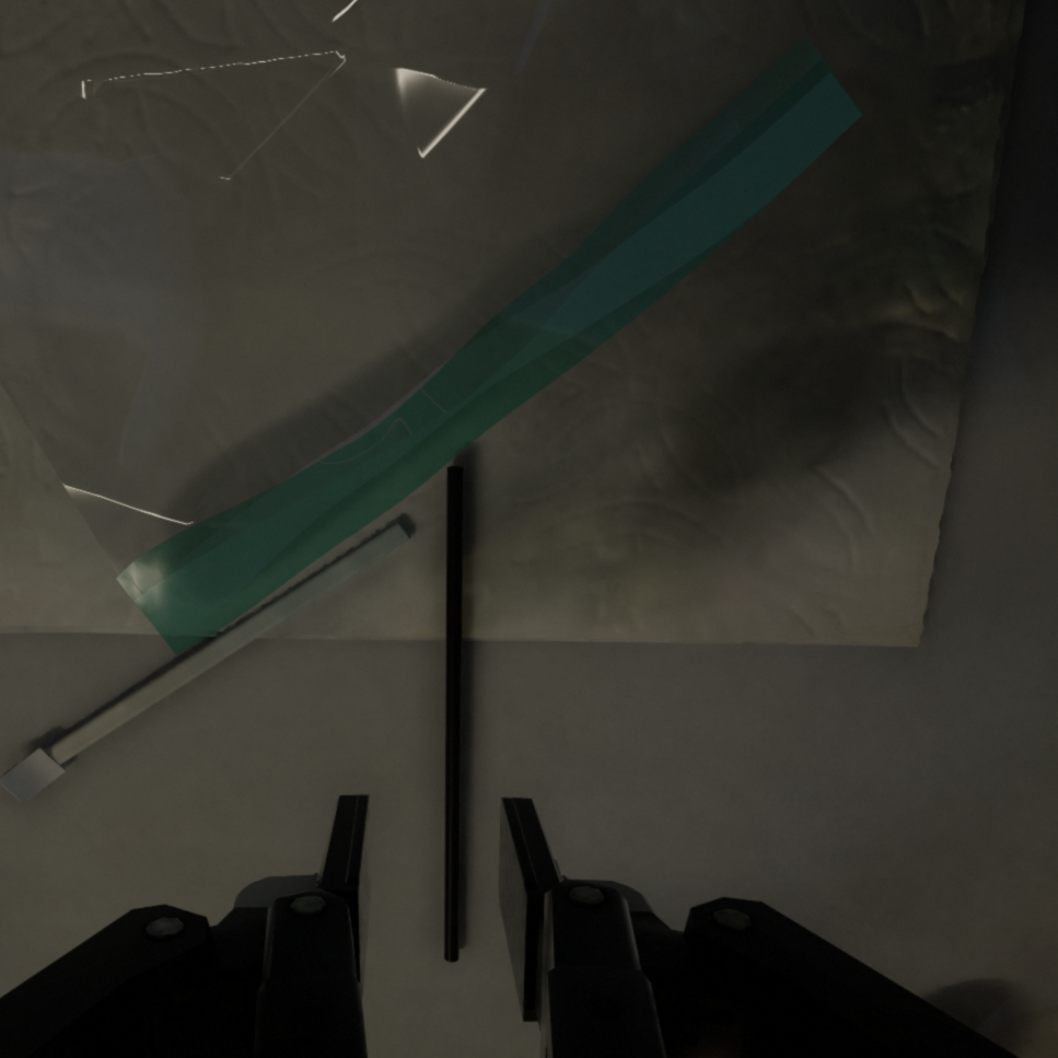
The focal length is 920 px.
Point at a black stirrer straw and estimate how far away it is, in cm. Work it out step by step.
Location: (450, 942)
Edge pixels: (452, 961), (455, 466)
Size in pixels = √((455 − 452)² + (961 − 466)²) = 495 px
Physical size ≈ 11.8 cm
Depth = focal length × physical size ÷ size in pixels = 920 × 11.8 ÷ 495 = 21.9 cm
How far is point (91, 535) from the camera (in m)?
0.204
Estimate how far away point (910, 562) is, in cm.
20.3
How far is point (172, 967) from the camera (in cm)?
11.7
